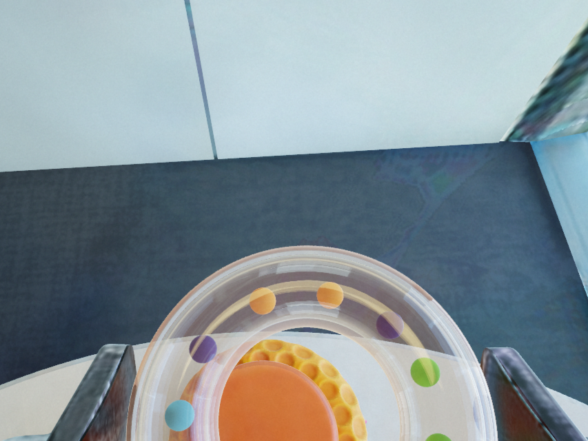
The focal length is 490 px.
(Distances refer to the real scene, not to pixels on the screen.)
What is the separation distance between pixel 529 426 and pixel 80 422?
0.085 meters

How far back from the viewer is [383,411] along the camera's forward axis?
12.46 inches

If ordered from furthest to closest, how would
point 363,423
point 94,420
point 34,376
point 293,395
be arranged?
1. point 34,376
2. point 363,423
3. point 293,395
4. point 94,420

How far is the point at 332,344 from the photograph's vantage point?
1.095 ft

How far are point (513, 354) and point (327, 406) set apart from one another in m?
0.049

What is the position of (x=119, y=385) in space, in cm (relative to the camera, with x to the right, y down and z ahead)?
(-3.8, 3.6, 10.5)

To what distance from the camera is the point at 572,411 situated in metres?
0.323

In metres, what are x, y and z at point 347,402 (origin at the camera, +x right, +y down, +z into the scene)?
(0.024, 0.081, 0.221)

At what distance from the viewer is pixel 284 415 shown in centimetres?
13.0

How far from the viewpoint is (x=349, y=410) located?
21.8 centimetres

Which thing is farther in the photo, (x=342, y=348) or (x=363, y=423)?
(x=342, y=348)

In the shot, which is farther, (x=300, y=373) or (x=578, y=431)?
(x=300, y=373)

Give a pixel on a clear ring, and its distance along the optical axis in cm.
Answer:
[441, 362], 11.0 cm

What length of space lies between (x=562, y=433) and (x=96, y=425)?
85 mm

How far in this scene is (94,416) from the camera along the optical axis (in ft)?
0.300

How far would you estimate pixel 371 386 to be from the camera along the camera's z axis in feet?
1.059

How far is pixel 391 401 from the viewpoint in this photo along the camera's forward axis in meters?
0.319
